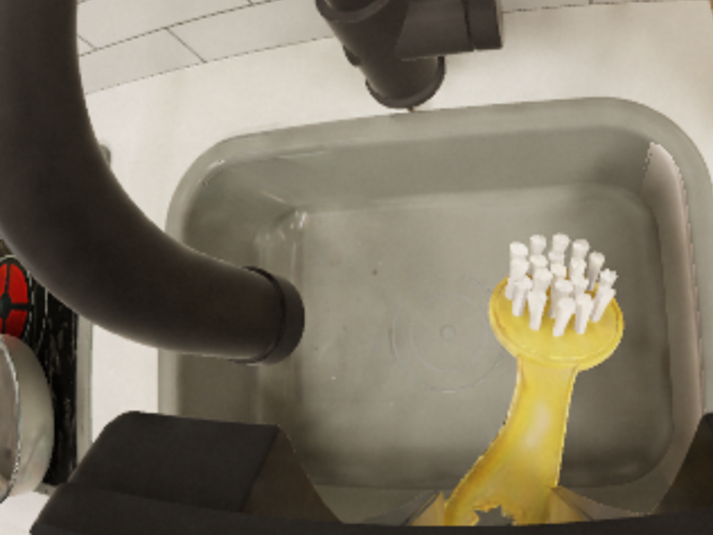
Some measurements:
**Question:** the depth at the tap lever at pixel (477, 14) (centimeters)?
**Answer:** 18 centimeters.

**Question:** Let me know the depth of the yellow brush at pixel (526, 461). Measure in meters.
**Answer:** 0.15 meters.

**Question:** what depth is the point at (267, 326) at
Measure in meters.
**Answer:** 0.14 meters.

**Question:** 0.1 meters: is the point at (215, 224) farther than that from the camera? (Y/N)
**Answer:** Y.

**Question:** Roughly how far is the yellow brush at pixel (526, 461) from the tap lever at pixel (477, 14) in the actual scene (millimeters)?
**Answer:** 147 millimeters.

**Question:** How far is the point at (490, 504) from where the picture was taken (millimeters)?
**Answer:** 151 millimeters.

